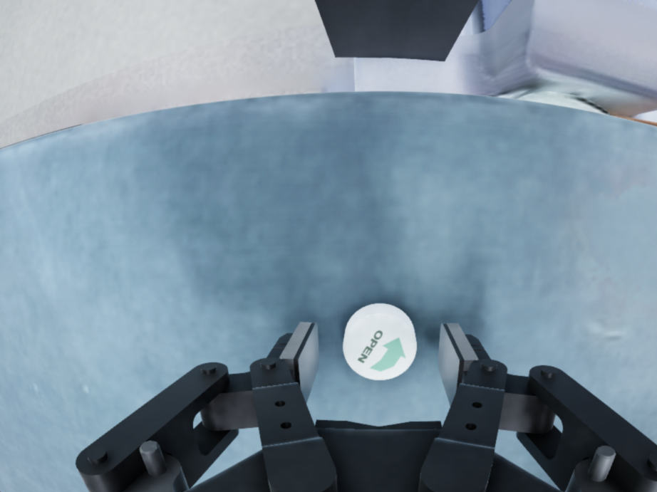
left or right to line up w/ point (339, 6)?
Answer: Left, that's it.
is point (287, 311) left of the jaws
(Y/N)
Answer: Y
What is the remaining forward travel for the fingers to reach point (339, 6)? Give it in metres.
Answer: I'd say 0.186 m.
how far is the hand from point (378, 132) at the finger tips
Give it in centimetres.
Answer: The gap is 9.0 cm.
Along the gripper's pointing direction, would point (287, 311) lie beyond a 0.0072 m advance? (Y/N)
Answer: Y
